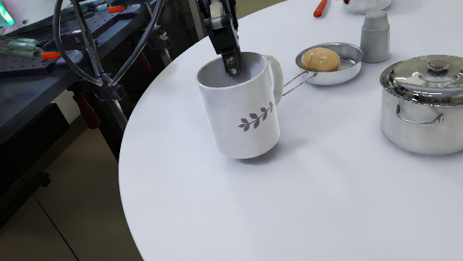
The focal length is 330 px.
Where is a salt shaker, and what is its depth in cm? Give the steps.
Pixel: (370, 45)
Endpoints: (374, 10), (375, 63)
Span in the image = √((375 - 374)² + (63 - 10)²) = 53 px
Real span ≈ 7.9 cm
Depth = focal length × real span / span in the image = 330 × 7.9 / 53 = 49.2 cm
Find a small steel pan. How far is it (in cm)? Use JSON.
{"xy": [352, 57], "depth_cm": 52.9}
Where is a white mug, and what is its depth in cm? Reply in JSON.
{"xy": [239, 101], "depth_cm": 33.7}
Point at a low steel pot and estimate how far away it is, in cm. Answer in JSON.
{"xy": [377, 4], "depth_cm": 64.6}
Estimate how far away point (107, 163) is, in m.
1.741
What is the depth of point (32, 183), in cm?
166.4
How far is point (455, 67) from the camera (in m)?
0.322
